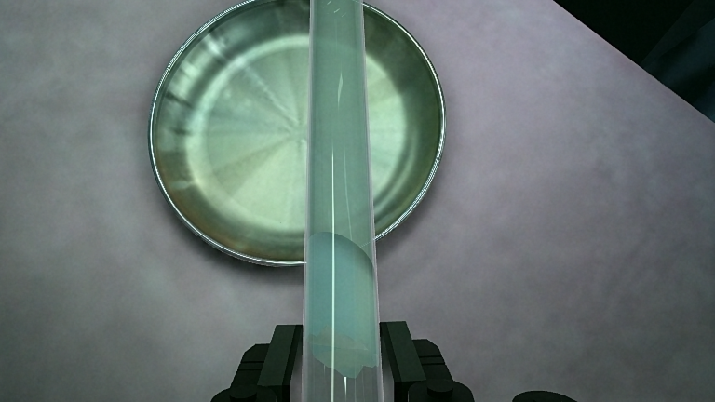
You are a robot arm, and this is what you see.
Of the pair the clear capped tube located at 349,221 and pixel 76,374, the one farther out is pixel 76,374.
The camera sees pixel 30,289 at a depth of 27.1 cm.
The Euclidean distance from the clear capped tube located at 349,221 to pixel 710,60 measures 67.7 cm.
